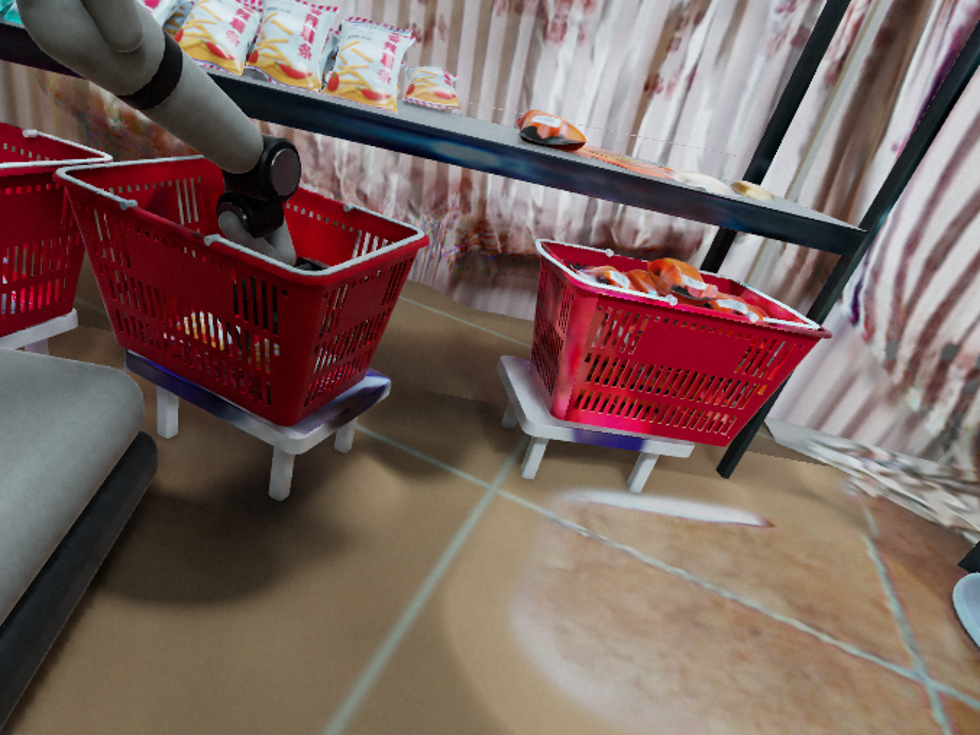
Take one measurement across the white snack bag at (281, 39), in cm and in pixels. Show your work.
Actual span ≈ 8.3 cm
Endpoints: (259, 35), (322, 49)
Span in pixels = √((322 − 259)² + (49 − 35)²) = 65 px
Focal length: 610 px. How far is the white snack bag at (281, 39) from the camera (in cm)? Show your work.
Distance from the camera = focal length × actual span / span in pixels = 610 × 8.3 / 65 = 77.9 cm
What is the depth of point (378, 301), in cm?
73.9
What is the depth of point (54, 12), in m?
0.399
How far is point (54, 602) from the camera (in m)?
0.493
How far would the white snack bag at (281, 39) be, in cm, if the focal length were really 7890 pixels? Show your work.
Distance from the camera = focal length × actual span / span in pixels = 7890 × 8.3 / 65 = 1007.5 cm
